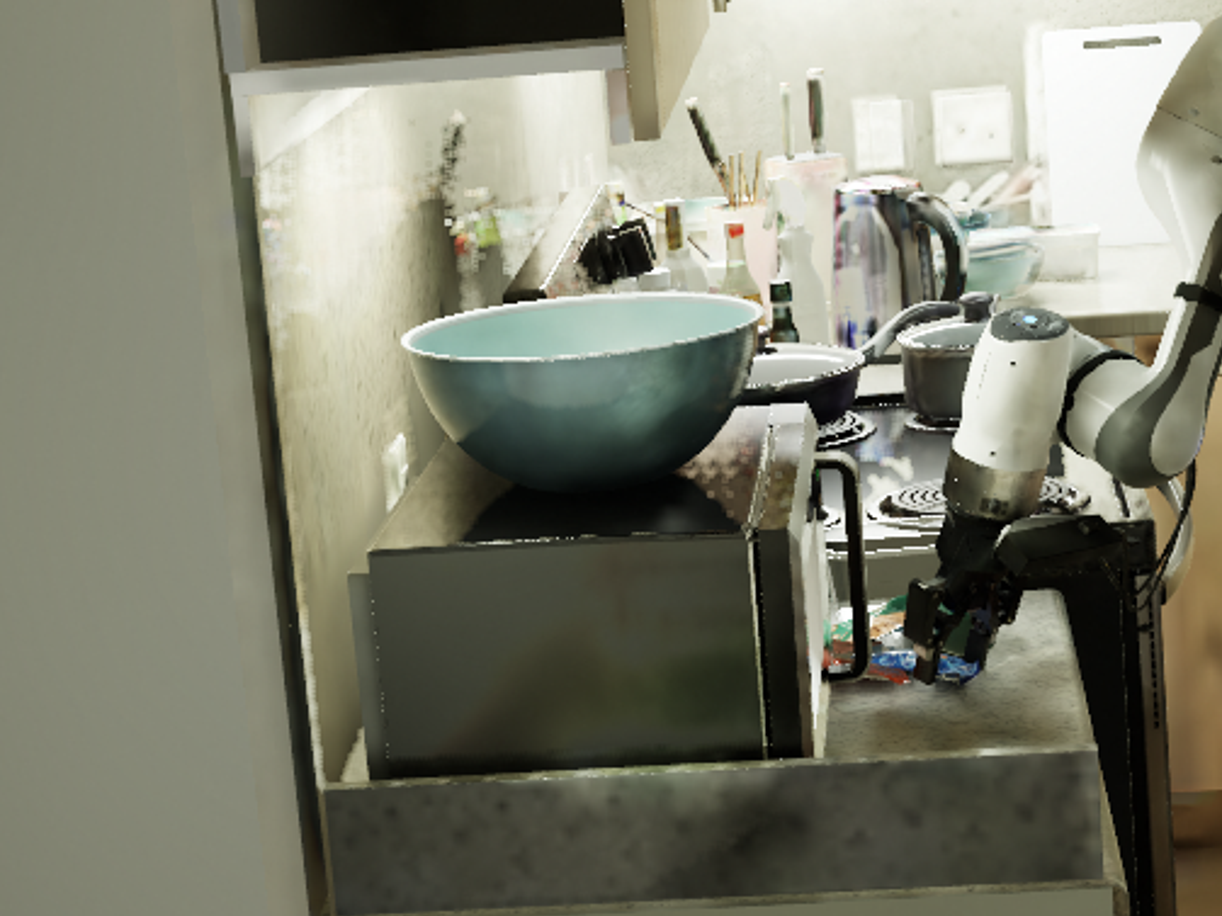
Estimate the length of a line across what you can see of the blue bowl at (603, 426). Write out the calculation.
Real size ≈ 25.4 cm
Edge pixels: (430, 407), (748, 380)
Size in pixels = √((748 − 430)² + (407 − 380)²) = 319 px
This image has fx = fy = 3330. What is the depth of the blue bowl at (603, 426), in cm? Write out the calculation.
Distance = focal length × real size ÷ size in pixels = 3330 × 25.4 ÷ 319 = 265.1 cm
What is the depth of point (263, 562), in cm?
246.4
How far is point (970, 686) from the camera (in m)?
3.051
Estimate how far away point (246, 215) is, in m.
2.497
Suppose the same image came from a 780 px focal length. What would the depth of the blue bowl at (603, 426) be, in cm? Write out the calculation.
Distance = focal length × real size ÷ size in pixels = 780 × 25.4 ÷ 319 = 62.1 cm
